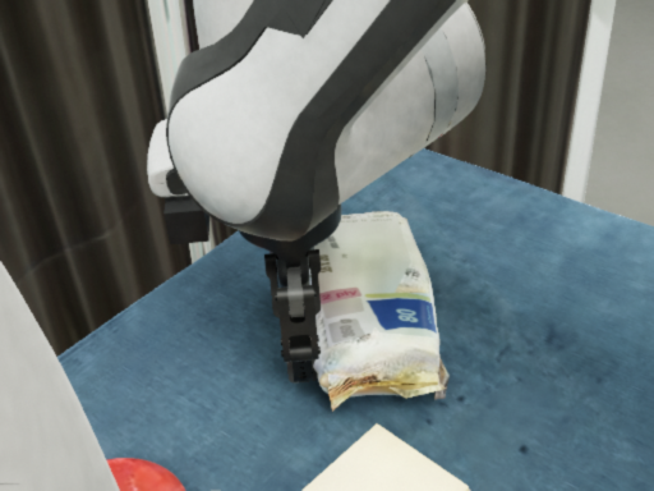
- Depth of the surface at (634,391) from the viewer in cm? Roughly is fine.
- Around 64cm.
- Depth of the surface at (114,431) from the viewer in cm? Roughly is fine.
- Around 62cm.
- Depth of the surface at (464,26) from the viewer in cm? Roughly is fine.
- Around 44cm.
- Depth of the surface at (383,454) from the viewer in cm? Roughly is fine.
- Around 51cm.
